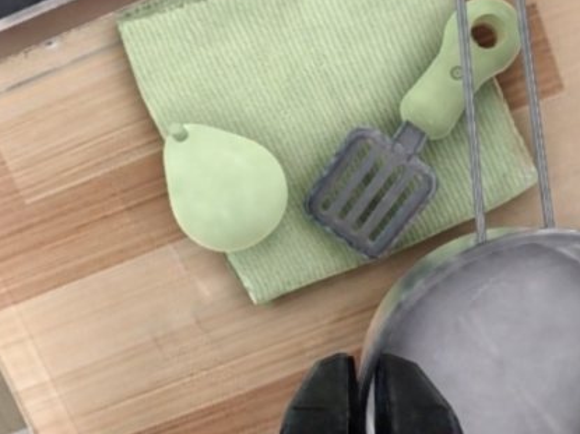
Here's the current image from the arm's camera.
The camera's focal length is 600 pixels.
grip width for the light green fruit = 34 millimeters
